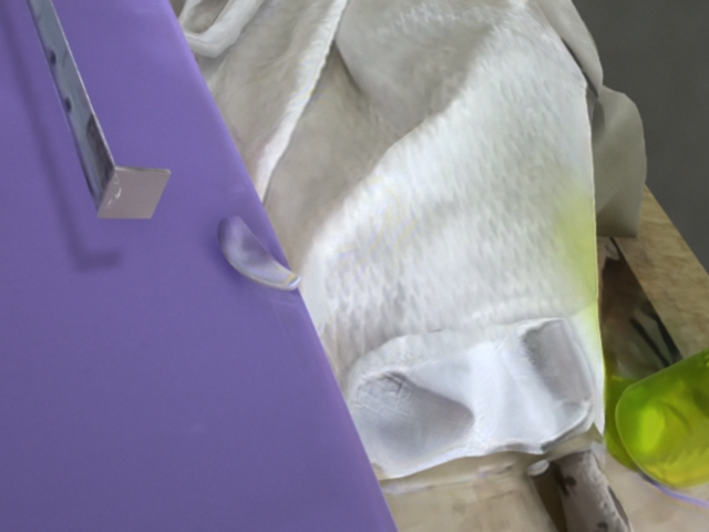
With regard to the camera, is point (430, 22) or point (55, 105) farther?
point (430, 22)

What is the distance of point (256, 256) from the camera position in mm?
163

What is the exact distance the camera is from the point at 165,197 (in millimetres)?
170

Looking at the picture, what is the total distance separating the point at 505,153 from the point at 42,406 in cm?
27.6

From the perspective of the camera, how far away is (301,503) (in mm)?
130

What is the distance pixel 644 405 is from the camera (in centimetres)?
36.0

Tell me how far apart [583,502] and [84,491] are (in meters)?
0.307

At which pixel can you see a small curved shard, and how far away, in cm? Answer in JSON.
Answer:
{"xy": [234, 231], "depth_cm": 16.6}

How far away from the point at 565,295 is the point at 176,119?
24.9 cm

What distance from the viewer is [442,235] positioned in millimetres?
295

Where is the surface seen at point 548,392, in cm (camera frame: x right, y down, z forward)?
(13.6, 8.8, 33.4)

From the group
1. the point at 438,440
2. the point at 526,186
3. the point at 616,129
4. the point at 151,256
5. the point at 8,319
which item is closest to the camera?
the point at 8,319

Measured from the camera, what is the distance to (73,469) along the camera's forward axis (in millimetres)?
118

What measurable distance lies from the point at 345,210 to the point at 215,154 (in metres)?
0.101

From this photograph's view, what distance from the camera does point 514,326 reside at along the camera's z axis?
298 millimetres

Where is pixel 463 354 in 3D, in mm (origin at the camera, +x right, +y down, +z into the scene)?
(65, 52, 288)

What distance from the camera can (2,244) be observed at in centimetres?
14.3

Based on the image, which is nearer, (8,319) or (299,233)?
(8,319)
